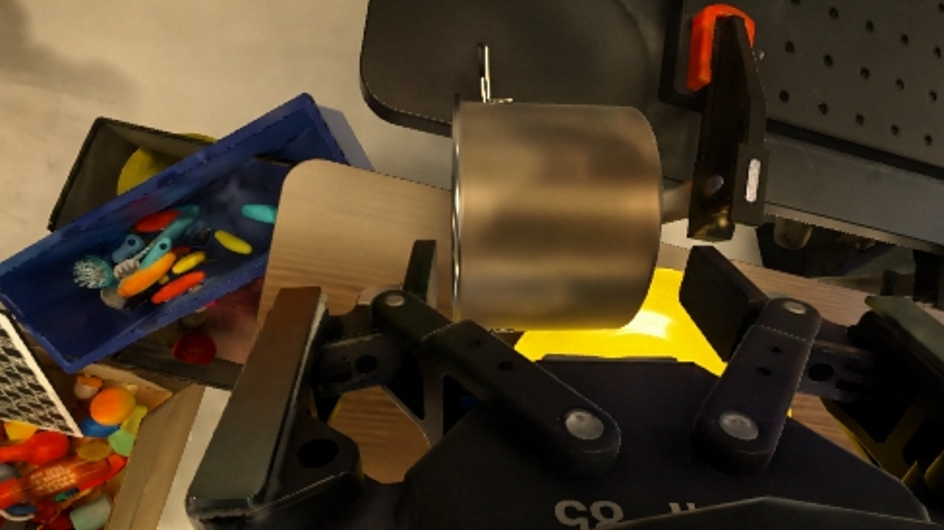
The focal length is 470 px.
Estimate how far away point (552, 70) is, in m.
0.218
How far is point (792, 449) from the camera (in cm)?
8.0
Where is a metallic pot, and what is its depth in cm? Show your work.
Location: (531, 192)
Edge pixels: (451, 187), (663, 187)
Span in pixels = 663 - 451 = 212 px
Real span ~ 6.8 cm
Depth = focal length * real span / span in pixels = 470 * 6.8 / 212 = 15.1 cm
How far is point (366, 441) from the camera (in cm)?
22.8
